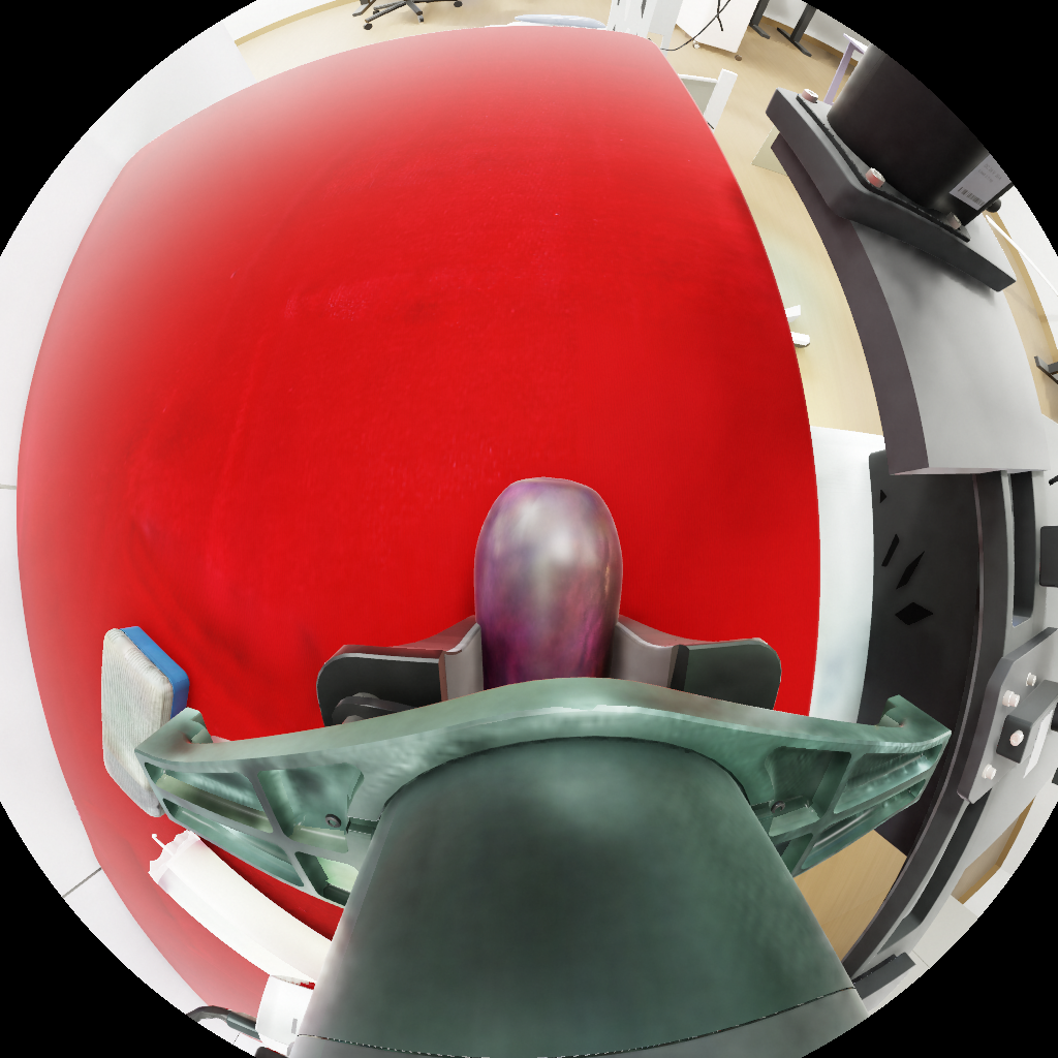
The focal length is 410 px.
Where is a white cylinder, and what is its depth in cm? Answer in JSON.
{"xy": [195, 848], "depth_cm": 13.1}
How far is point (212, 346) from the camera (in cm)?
15.6
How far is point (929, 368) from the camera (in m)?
0.11
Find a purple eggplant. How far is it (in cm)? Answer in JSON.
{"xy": [561, 538], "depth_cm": 10.3}
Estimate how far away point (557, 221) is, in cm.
15.9
